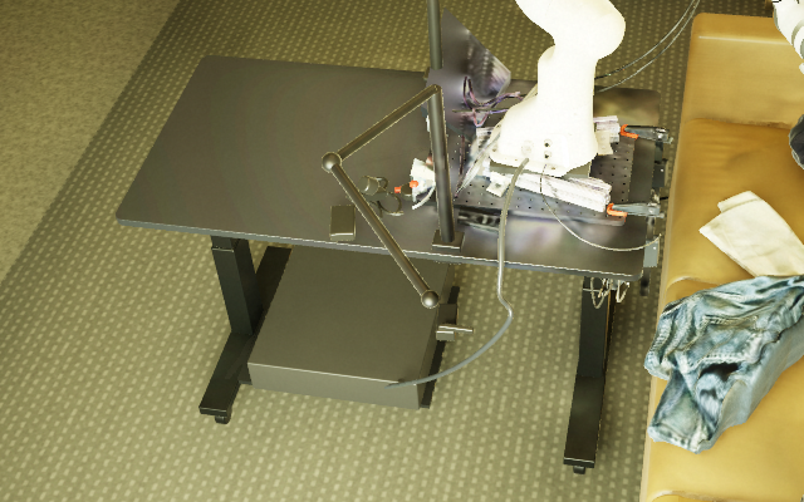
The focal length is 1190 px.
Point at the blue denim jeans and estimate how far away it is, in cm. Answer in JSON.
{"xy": [694, 343], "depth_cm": 242.3}
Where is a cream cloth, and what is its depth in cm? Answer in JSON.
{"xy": [736, 229], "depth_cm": 273.1}
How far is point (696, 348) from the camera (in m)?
2.40
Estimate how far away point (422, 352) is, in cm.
285.6
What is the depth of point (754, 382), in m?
2.28
